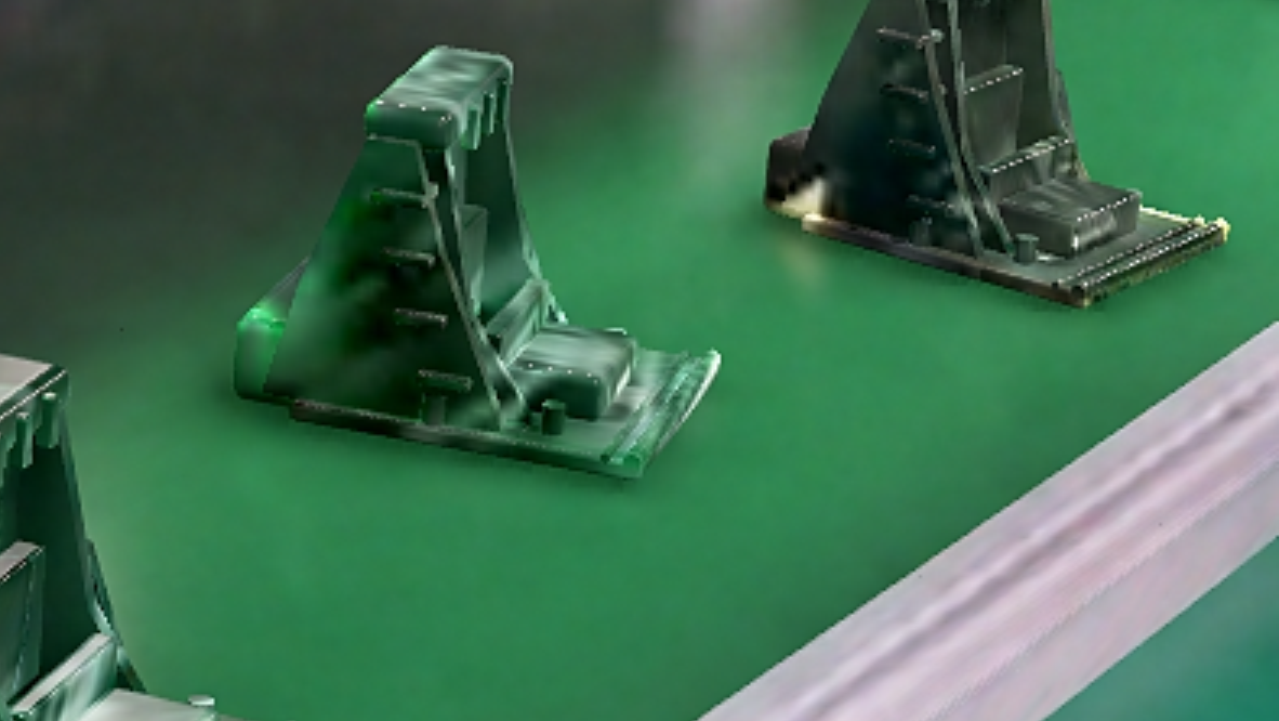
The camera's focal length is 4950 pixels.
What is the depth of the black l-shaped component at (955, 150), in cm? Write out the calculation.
Actual size ≈ 6.4 cm
Endpoints: (867, 7), (1049, 301)
Size in pixels = sqrt((1049 - 867)^2 + (301 - 7)^2) = 346 px
Depth = focal length * actual size / size in pixels = 4950 * 6.4 / 346 = 91.6 cm
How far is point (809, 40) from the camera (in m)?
1.06
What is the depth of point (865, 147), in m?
0.92
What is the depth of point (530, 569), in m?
0.77
